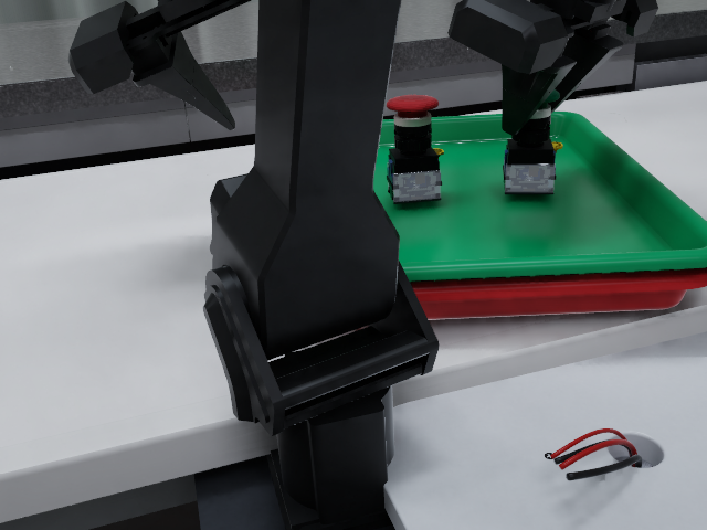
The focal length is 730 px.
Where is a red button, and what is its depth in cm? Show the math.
Pixel: (408, 180)
Opposite edges: (415, 94), (415, 202)
Size in pixels = 202 − 94 = 108 px
Physical size ≈ 7.8 cm
Distance from the camera = focal length × physical size ÷ size in pixels = 730 × 7.8 ÷ 108 = 52.7 cm
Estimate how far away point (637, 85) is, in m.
1.001
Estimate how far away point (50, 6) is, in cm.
136.1
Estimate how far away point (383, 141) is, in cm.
70.3
